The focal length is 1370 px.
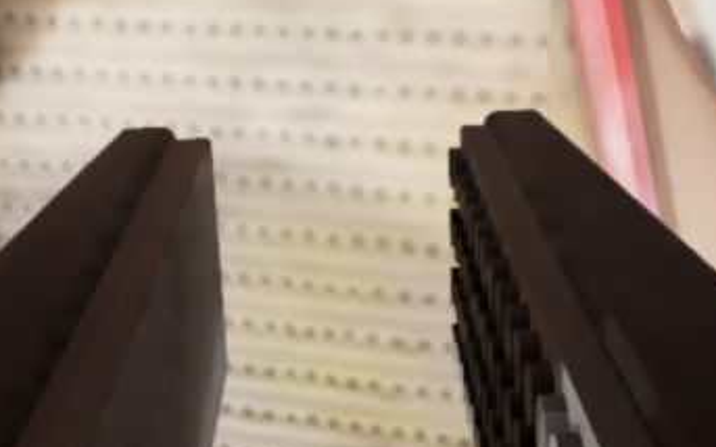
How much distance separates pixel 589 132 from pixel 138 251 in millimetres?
146

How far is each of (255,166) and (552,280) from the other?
165mm

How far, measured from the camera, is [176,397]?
8.0 cm

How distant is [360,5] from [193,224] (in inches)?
5.09

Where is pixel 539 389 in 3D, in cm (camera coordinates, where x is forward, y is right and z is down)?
(6.3, 0.8, 0.8)

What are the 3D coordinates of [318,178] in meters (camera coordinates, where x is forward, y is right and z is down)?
(0.230, -0.007, -0.007)

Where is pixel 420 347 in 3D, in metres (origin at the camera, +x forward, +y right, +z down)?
(0.237, 0.011, 0.021)

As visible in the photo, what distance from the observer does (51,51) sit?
0.236m

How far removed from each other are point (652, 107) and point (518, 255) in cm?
14.2

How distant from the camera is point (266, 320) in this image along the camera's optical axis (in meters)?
0.243

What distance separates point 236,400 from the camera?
251 mm

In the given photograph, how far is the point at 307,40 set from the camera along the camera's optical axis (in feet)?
0.728

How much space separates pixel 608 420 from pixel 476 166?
44 mm

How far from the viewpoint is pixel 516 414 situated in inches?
2.82

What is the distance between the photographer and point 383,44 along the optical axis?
219mm

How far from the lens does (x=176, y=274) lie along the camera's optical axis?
0.083 metres

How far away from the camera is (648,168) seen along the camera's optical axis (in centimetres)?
20.9
